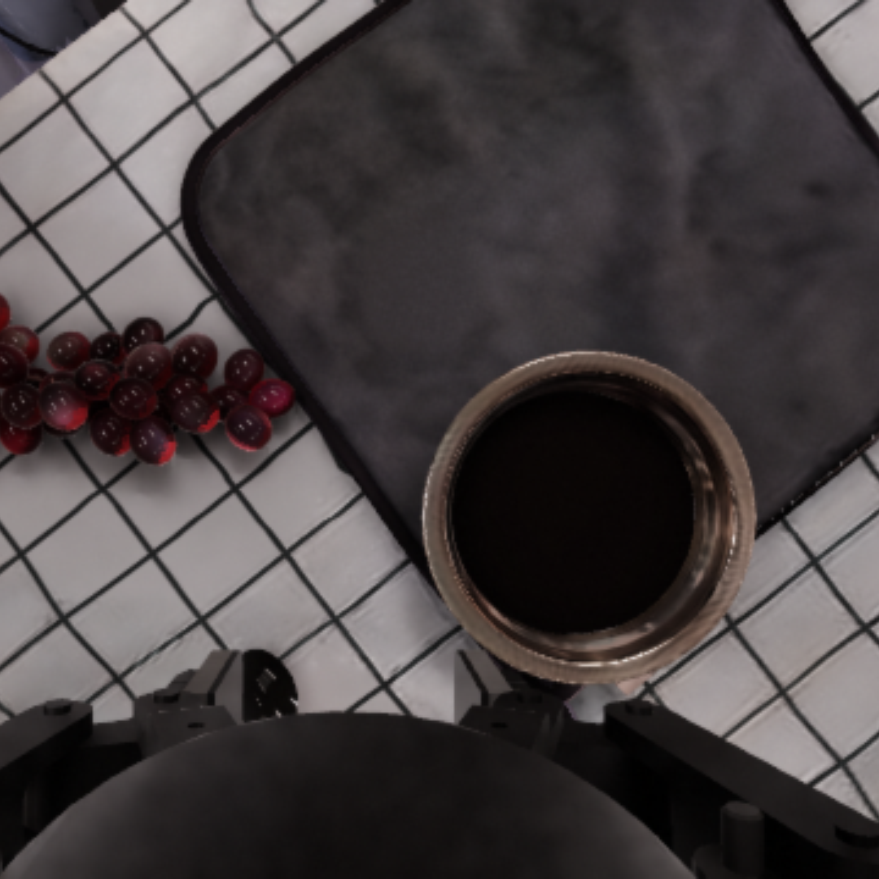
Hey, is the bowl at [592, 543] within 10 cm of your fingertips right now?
Nope.
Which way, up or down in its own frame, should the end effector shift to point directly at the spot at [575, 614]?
In the tool frame, the vertical direction toward the spot at [575, 614] is down.
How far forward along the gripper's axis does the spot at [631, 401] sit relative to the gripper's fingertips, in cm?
That'd be 15.0 cm.
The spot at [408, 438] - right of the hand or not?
Yep.
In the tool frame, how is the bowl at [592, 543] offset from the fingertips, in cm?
Move the gripper 10.5 cm right, 1.7 cm up and 15.6 cm forward.
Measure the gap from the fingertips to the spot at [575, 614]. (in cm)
Approximately 18.4 cm.
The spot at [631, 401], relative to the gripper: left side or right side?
Right for the spot at [631, 401].
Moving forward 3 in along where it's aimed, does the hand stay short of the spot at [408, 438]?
Yep.
